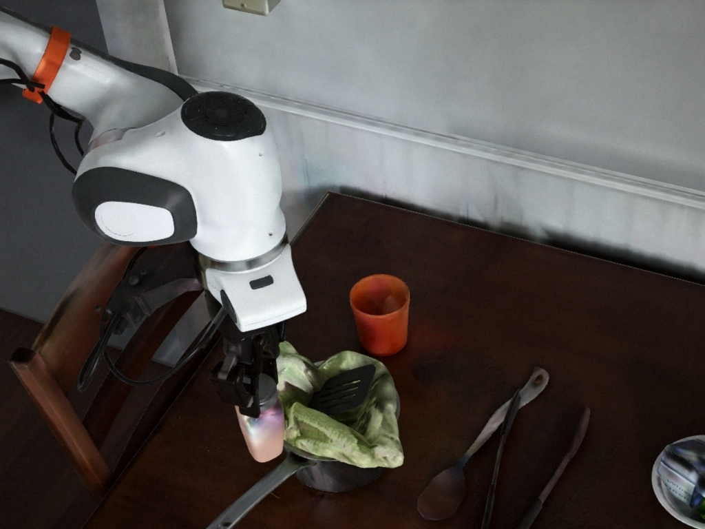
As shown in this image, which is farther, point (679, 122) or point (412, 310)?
point (412, 310)

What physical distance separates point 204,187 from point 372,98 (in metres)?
0.762

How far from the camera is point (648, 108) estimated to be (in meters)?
1.576

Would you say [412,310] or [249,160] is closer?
[249,160]

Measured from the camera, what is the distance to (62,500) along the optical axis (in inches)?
97.20

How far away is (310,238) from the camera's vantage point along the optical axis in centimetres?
181.6

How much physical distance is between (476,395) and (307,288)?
0.302m

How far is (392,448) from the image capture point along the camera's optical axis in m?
1.391

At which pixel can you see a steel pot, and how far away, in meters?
(334,480), 1.458 meters

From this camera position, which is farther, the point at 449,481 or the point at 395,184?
the point at 395,184

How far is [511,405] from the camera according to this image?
1516 millimetres

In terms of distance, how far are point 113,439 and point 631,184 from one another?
133.8cm

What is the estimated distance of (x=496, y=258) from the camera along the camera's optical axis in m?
1.754

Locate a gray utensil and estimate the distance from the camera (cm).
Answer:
(448, 494), 146.3 cm

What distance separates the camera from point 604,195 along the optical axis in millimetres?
1690

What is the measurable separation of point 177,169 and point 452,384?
0.653m

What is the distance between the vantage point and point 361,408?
58.83 inches

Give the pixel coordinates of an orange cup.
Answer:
(379,304)

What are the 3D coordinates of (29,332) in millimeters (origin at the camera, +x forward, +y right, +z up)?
(2813, -723, -152)

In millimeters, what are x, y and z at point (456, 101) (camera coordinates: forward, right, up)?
(1710, 142, 222)
